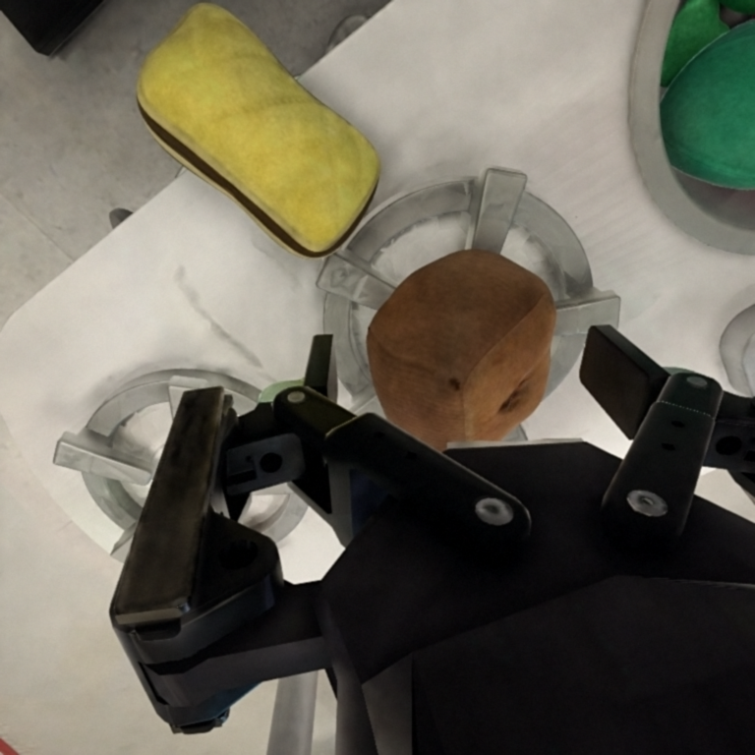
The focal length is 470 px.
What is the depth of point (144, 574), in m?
0.067
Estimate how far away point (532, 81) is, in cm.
18.9
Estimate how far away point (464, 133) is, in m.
0.197
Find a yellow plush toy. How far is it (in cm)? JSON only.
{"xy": [257, 159], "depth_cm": 15.2}
